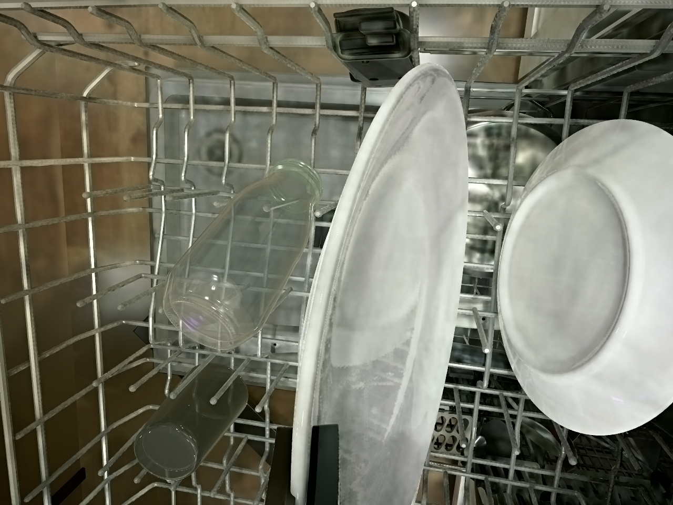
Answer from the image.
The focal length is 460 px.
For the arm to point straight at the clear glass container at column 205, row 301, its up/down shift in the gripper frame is 3 centimeters down.
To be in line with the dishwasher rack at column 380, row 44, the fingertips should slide 3 centimeters right.
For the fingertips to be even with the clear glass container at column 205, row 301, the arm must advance 16 centimeters.
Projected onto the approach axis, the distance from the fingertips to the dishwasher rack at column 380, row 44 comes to 18 centimeters.
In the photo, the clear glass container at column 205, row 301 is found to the left of the gripper.
